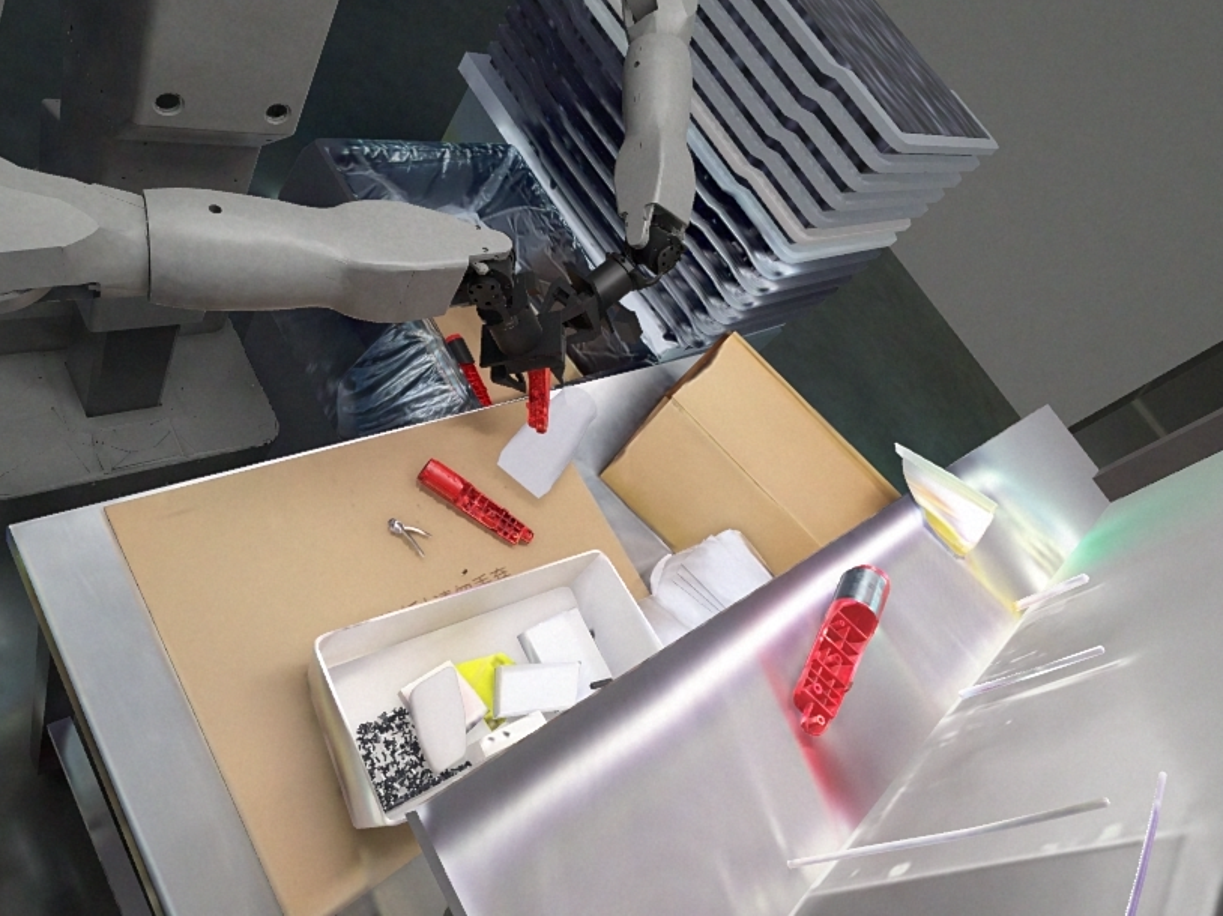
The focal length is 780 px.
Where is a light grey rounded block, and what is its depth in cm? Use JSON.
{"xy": [440, 712], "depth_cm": 80.9}
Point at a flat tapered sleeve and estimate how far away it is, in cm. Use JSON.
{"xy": [540, 473], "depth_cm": 106.2}
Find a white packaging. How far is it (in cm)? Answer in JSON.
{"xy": [727, 572], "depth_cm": 109.4}
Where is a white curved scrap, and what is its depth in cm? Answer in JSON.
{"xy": [953, 521], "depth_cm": 82.1}
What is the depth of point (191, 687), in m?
0.732
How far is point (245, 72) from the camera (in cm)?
87.1
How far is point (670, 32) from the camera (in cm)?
115.6
